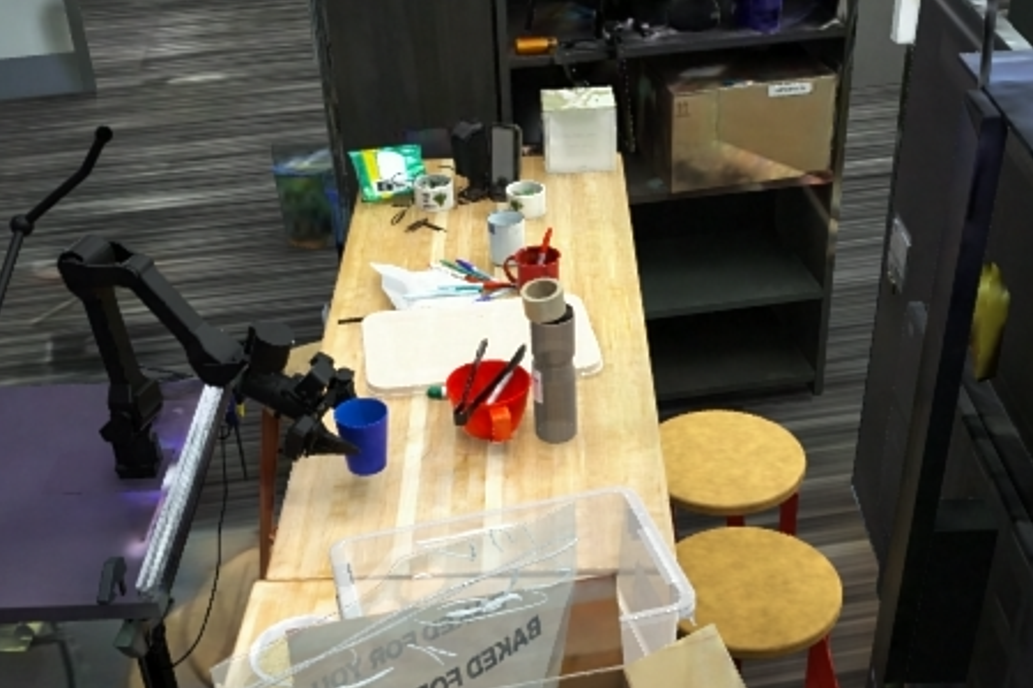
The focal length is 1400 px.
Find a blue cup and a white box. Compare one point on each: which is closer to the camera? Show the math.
Blue cup: pixel (364, 424), depth: about 214.7 cm
White box: pixel (592, 130), depth: about 308.5 cm
Comparison: 214.7 < 308.5
Answer: blue cup
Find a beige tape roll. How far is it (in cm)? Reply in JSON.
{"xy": [537, 291], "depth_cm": 215.0}
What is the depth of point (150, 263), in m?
2.077
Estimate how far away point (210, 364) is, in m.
2.087
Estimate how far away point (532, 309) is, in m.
2.110
